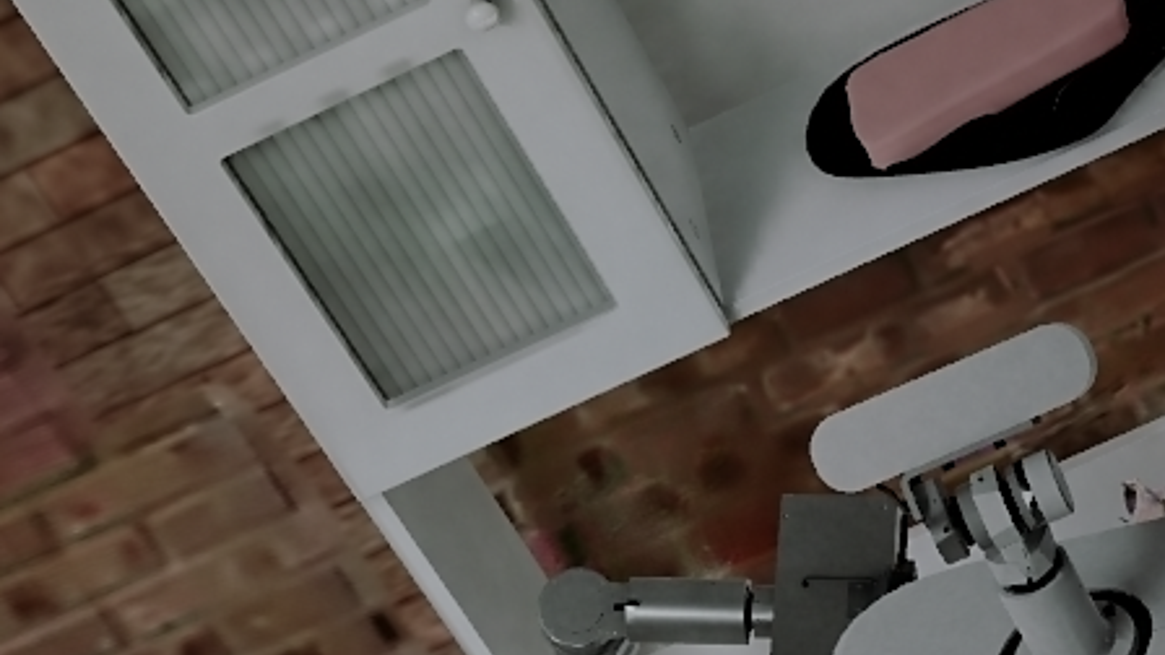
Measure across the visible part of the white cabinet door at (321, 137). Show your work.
Actual size ≈ 30.0 cm
Opposite edges: (169, 227), (543, 7)
Apparent size = √((543 − 169)² + (227 − 7)²) = 434 px
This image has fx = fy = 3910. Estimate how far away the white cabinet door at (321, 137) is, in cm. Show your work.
Depth = focal length × actual size ÷ apparent size = 3910 × 30.0 ÷ 434 = 270.3 cm
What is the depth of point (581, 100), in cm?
263.6
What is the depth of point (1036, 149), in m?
2.741
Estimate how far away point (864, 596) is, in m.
2.720
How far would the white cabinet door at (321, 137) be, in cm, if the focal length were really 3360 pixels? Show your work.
Depth = focal length × actual size ÷ apparent size = 3360 × 30.0 ÷ 434 = 232.3 cm
